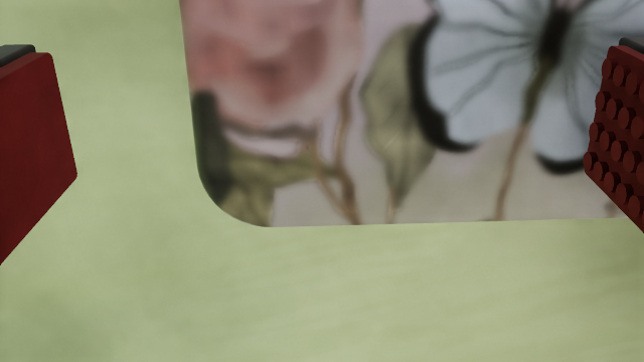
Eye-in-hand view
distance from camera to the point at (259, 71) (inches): 4
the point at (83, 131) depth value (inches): 8
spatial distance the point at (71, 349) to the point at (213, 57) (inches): 7
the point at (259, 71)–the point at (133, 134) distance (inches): 4
